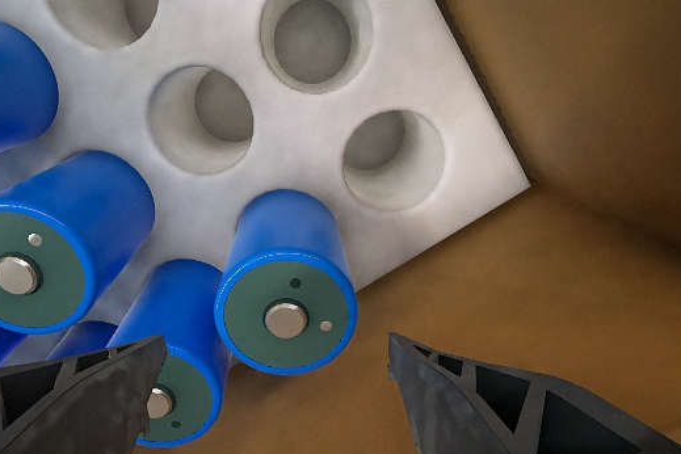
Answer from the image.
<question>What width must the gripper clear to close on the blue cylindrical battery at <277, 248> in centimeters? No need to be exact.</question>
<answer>around 4 cm</answer>
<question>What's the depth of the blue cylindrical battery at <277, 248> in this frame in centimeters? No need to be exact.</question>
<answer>around 12 cm</answer>
